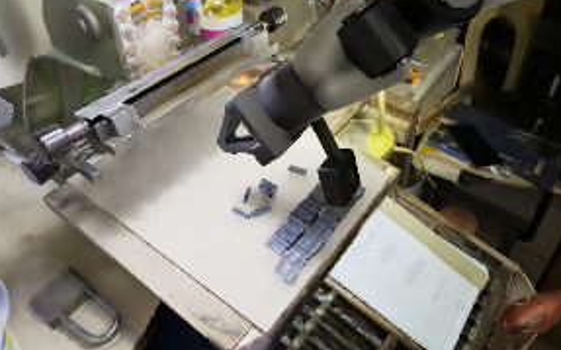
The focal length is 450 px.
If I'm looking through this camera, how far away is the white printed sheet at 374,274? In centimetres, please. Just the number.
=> 88.5
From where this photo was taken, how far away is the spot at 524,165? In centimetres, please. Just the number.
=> 109.7
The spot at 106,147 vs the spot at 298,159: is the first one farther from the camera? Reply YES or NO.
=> NO
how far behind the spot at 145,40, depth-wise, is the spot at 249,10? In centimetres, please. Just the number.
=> 59.8
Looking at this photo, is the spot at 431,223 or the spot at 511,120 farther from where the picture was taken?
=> spot at 511,120
